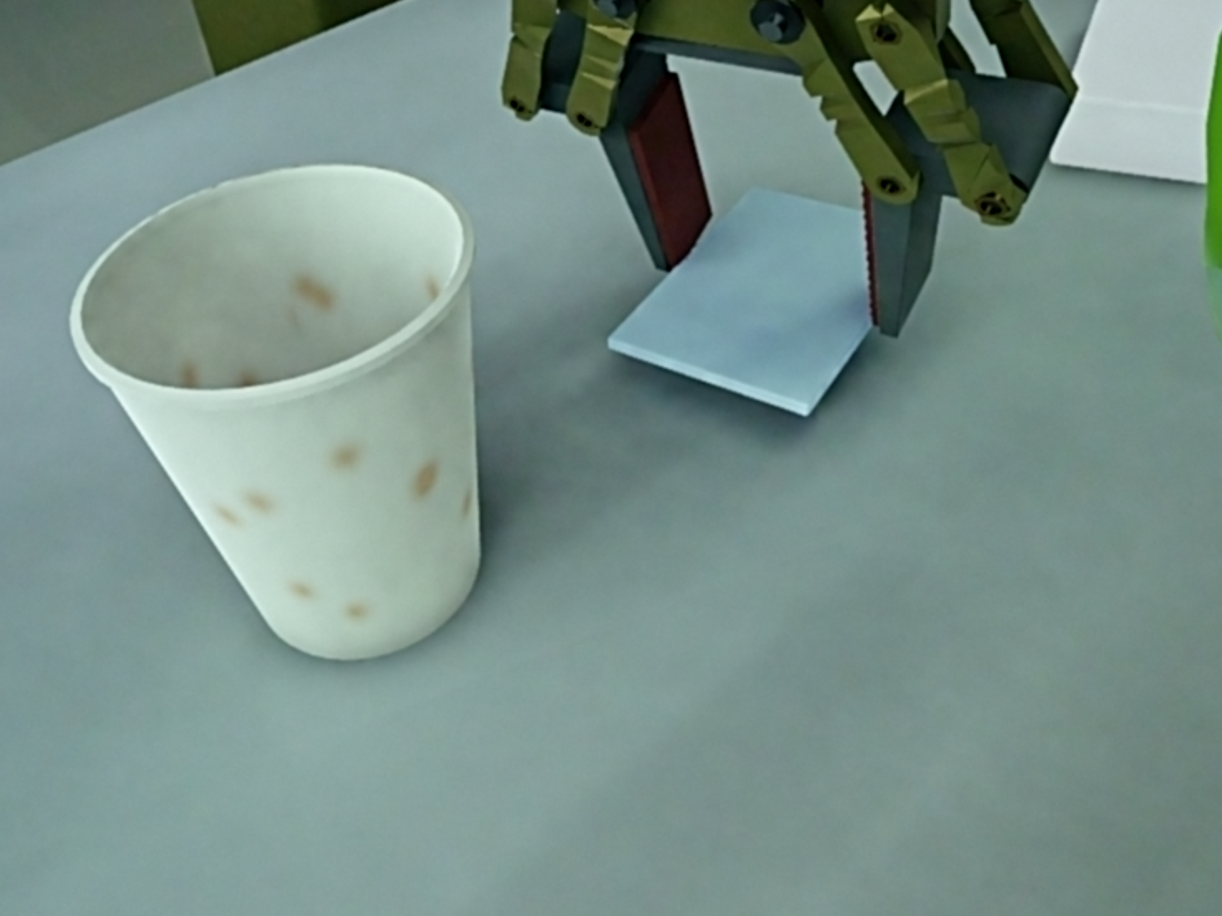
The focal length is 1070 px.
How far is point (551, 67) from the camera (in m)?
0.260
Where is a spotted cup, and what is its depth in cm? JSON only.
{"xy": [318, 484], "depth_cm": 19.1}
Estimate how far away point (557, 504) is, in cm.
26.4
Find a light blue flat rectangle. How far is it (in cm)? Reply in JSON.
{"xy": [735, 306], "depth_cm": 28.2}
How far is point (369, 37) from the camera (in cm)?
50.4
